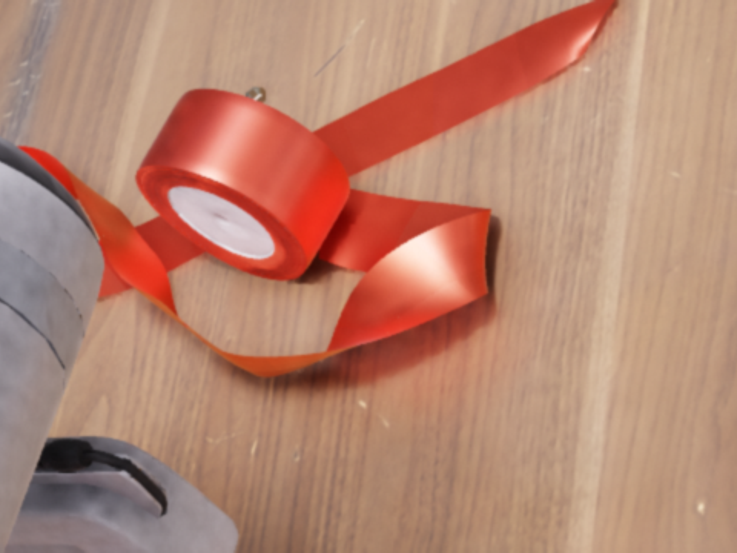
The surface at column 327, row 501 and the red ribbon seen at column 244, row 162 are 152 mm apart.
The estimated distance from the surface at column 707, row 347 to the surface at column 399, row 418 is 138 mm.
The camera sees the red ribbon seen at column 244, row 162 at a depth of 1050 mm.
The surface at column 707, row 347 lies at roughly 960 mm from the camera.
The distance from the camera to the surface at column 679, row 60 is 1066 mm.
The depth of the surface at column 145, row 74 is 1256 mm.
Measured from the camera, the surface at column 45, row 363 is 761 mm away.
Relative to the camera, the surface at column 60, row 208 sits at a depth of 774 mm.
